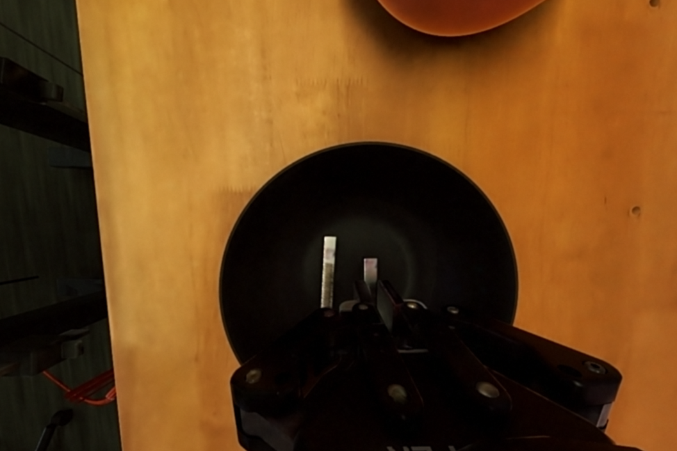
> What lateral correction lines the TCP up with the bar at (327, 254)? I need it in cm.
left 3.0
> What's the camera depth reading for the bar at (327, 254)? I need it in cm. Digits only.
18.3
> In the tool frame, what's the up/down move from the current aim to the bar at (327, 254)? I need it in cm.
up 2.3
